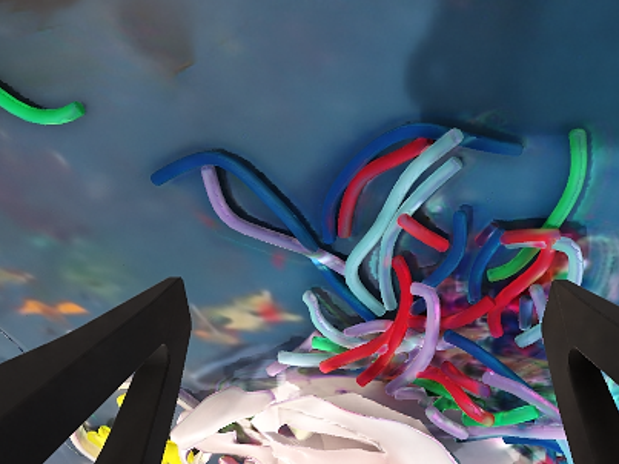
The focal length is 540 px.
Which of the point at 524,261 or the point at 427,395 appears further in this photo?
the point at 427,395

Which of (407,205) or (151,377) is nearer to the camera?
(151,377)

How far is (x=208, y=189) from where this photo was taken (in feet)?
0.806

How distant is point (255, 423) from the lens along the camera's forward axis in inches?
11.39

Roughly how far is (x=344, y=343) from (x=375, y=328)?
0.017 meters

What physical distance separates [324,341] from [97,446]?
188 mm

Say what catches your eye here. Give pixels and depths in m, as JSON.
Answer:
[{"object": "blue curved strand", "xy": [380, 146], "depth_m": 0.229}, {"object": "light purple pipe cleaner", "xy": [337, 263], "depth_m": 0.262}]

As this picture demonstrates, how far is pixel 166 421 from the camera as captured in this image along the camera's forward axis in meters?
0.107

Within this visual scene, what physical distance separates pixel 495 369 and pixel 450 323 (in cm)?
3.3

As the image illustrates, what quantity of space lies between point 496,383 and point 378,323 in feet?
0.207

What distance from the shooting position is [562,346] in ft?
0.341

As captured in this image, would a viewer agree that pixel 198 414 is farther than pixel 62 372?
Yes

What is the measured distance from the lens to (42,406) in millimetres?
67

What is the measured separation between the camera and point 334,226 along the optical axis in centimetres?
25.4

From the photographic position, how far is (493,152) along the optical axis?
22.3cm

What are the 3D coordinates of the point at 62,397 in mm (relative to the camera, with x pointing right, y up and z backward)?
(-32, -21, -72)

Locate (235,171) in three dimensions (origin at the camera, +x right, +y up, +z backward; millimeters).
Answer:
(-32, 27, -241)

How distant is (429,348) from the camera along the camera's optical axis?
0.255 m
